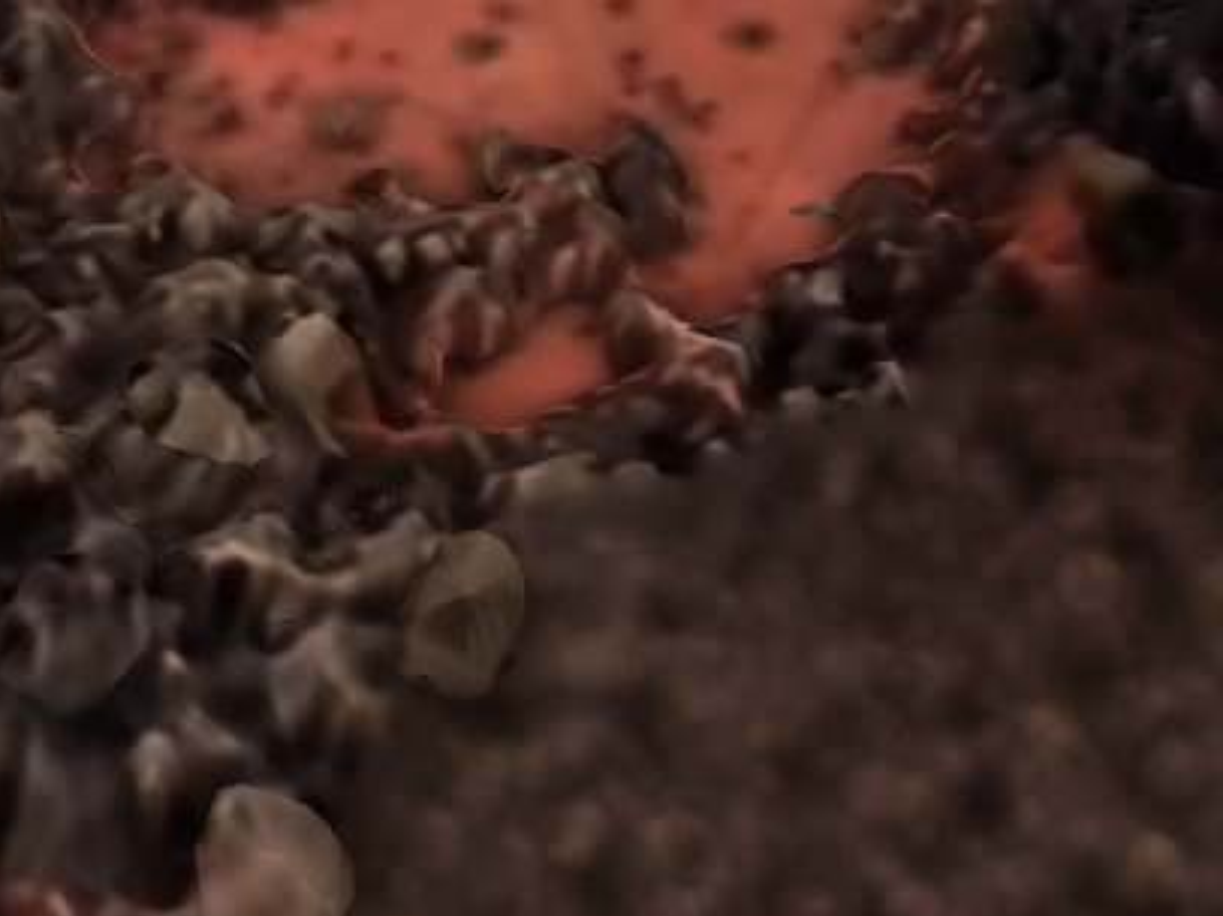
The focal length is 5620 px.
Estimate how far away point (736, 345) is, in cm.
66.4
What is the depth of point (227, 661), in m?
0.641
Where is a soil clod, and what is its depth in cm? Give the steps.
Location: (254, 836)
Edges: (199, 858), (349, 904)
Size in the image = √((349 − 199)² + (904 − 858)²) = 157 px
True size ≈ 1.8 cm
Distance from the camera = focal length × true size ÷ size in the image = 5620 × 1.8 ÷ 157 = 64.4 cm
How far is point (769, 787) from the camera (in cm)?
63.7
